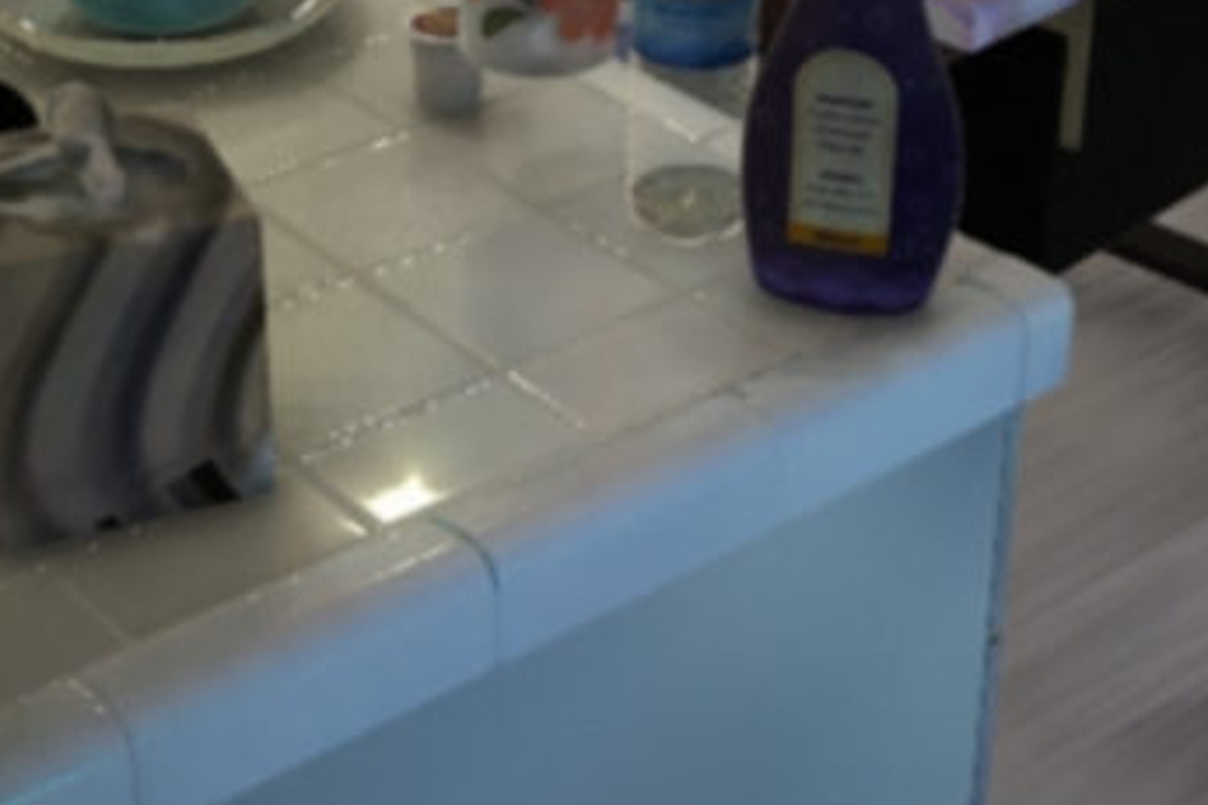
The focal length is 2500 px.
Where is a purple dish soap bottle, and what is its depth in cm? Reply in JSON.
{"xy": [884, 148], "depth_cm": 111.8}
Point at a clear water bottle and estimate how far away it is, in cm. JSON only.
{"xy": [691, 85], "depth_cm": 117.7}
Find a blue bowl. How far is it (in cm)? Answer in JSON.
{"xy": [201, 8], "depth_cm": 139.5}
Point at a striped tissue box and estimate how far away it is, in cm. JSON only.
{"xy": [71, 309], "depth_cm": 95.0}
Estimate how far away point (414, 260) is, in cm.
120.2
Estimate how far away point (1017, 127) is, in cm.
203.0
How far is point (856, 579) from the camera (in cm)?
117.0
